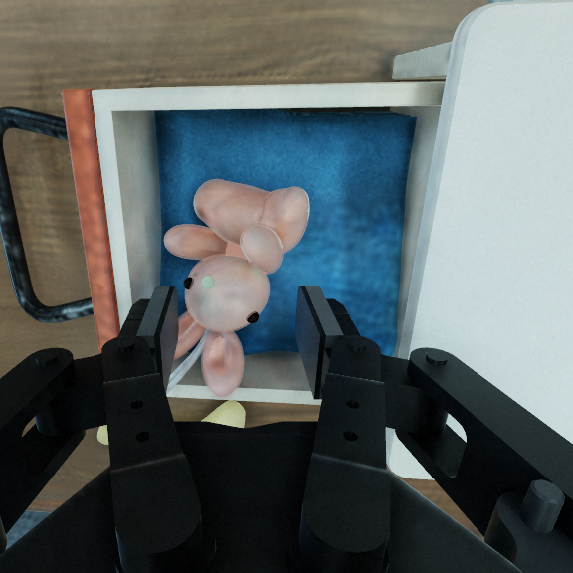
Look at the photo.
need the TCP aimed at the pink bunny toy at [264, 231], camera frame up or down? up
What's the planar correction from the current tool axis to the spot at [125, 25]? left 50 millimeters, then up 98 millimeters
Is the gap between the fingertips and the spot at [55, 271] smaller than 300 millimeters? Write 1 for yes and 0 for no. 1
What's the approach-axis offset to the pink bunny toy at [264, 231] from the fingertips? 5 millimeters
remaining gripper advance to the spot at [125, 25]? 94 millimeters
Give the horizontal offset in the image from the fingertips to the pink bunny toy at [264, 231]. right 9 millimeters
